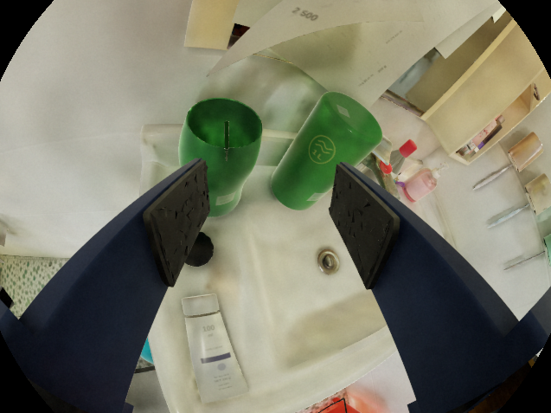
Q1. The white tube at <213, 365> — depth in cm? No need to be exact. Digits only.
A1. 21

Q2. how far apart the green container at <353, 123> and the pink pump bottle at <426, 185>
Measure in cm. No need to be exact. Digits only.
A2. 44

Q3. Which is the closer of the two, the green container at <353, 123> or the pink pump bottle at <426, 185>?
A3. green container

Q4. What's the range from the camera to the surface at <204, 359> in cm? No need to be exact. Digits only.
A4. 21

Q5. Answer this for the image: the surface at <174, 108> closer to the camera than the surface at <427, 103>? Reply YES or NO.
A5. YES

Q6. What's the spatial distance between the surface at <256, 258> and the white tube at <213, 365> in cm? No need to be exact. Digits only.
A6. 20

Q7. the surface at <135, 133> further than 20 cm from cam
Reply YES or NO.
A7. YES

